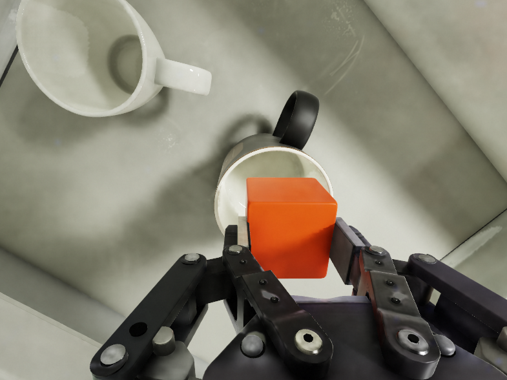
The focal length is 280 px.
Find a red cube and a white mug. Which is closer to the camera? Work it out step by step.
Red cube: pixel (296, 232), depth ≈ 15.3 cm
White mug: pixel (86, 26), depth ≈ 19.4 cm
Depths: 15.3 < 19.4
Answer: red cube
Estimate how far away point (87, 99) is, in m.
0.194
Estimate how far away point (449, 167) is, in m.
0.293
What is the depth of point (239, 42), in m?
0.243
